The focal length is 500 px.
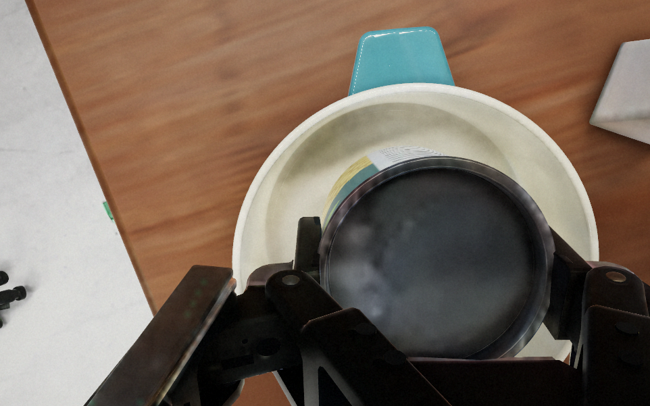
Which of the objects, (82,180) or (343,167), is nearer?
(343,167)

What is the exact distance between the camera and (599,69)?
221 millimetres

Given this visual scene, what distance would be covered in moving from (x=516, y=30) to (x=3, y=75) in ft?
3.422

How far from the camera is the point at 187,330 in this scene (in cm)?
9.6

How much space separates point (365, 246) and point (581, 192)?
0.079 meters

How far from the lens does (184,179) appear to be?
9.14 inches

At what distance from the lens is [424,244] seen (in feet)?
0.467

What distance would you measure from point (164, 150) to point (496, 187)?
0.501 feet

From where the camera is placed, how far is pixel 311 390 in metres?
0.102

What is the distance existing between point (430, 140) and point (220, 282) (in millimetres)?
139

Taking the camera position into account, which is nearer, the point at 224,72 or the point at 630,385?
the point at 630,385

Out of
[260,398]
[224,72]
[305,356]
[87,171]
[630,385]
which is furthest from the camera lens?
[87,171]

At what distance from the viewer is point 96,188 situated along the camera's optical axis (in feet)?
3.275

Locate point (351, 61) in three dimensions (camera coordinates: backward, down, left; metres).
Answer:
(-0.222, -0.063, -0.011)

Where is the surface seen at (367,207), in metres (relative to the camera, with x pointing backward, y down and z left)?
(-0.140, 0.001, -0.012)

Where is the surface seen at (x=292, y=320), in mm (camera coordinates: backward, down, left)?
(-106, 25, 7)

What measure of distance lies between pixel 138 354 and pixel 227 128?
0.501ft

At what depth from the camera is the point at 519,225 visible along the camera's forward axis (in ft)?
0.464

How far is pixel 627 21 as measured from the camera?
0.217 metres

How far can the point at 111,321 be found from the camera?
1042 mm

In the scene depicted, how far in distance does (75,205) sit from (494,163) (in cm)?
97.0

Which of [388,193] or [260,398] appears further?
[260,398]

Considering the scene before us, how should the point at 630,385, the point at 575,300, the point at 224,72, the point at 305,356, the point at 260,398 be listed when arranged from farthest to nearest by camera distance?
1. the point at 260,398
2. the point at 224,72
3. the point at 575,300
4. the point at 305,356
5. the point at 630,385
